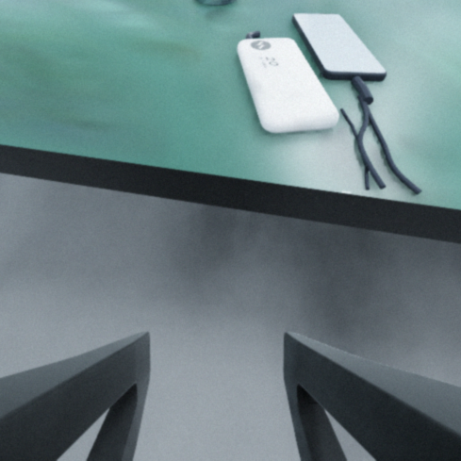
Input: Hey, is the dark grey cable at <365, 93> within 40 cm of your fingertips right now?
Output: Yes.
Input: Say whether the arm needs to shift left or right to align with the white power bank.
Output: Going by the photo, right.
Input: What is the projected distance from the fingertips to the white power bank along the approach direction? In cm, please.
Output: The white power bank: 22 cm.
Input: Which is closer to the manipulator's fingertips, the phone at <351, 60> or the point at <292, 122>?
Output: The point at <292, 122> is the nearer one.
Input: I need to point straight at the point at <355, 60>. How much left/right, how much up/down? In cm, please.
Output: 16 cm to the right and 17 cm up, then it's aligned.
